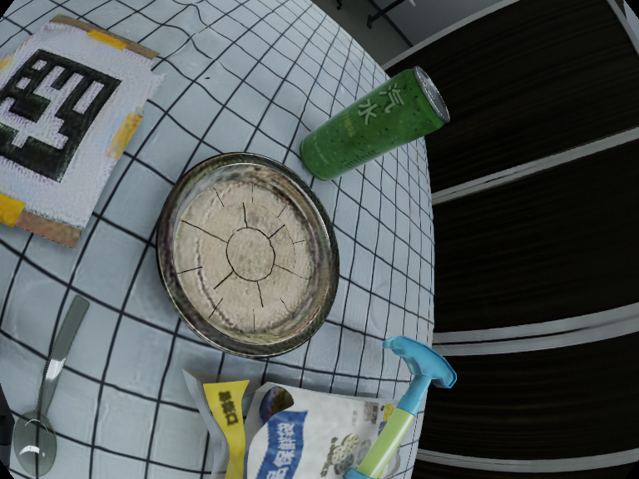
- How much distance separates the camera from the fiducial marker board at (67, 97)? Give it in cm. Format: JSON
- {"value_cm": 10.9}
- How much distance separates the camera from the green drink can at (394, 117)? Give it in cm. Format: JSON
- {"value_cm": 18.3}
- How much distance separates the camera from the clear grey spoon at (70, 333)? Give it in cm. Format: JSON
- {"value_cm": 9.8}
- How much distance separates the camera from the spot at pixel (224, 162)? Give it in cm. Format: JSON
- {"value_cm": 15.4}
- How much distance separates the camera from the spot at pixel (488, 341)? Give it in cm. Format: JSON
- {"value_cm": 46.7}
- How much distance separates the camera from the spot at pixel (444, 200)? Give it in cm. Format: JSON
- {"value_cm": 79.9}
